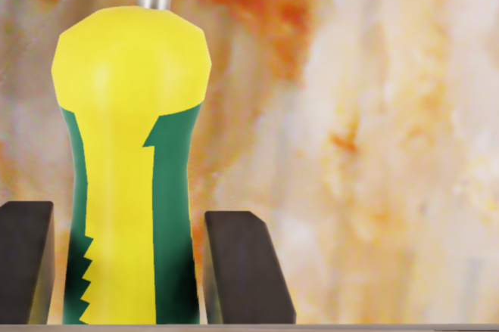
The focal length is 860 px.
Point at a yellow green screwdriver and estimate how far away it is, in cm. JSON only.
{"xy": [148, 50], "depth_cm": 13.1}
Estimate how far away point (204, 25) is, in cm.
48.4
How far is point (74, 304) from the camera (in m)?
0.148
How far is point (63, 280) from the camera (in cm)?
52.0
